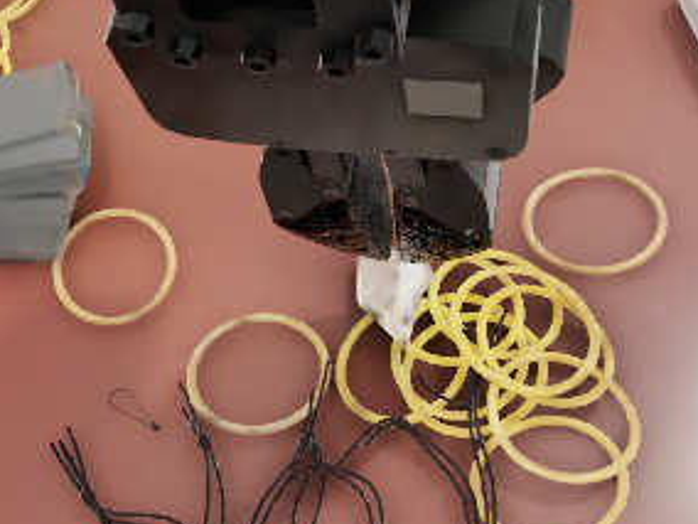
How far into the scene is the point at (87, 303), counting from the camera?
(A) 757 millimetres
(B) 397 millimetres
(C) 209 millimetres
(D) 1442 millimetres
B
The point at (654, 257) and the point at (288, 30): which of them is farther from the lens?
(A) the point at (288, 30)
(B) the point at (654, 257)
B
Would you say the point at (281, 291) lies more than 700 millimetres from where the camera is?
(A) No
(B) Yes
A
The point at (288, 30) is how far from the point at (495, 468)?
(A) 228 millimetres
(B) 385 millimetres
A
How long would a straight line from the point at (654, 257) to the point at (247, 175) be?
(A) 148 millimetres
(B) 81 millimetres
A
